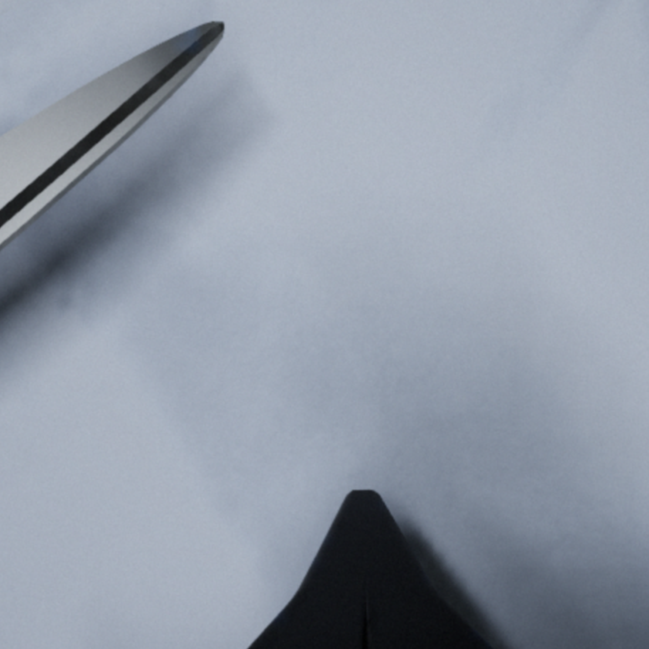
Which is at less depth: point (172,200) or point (547,524)?
point (547,524)
the depth at point (188,570) in cm? Number only.
13.0
Which is nearer to us in this shot, point (307,188) or point (64,134)?
point (64,134)
What distance separates point (64,134) from point (547,524) in cm? Number only.
10.6
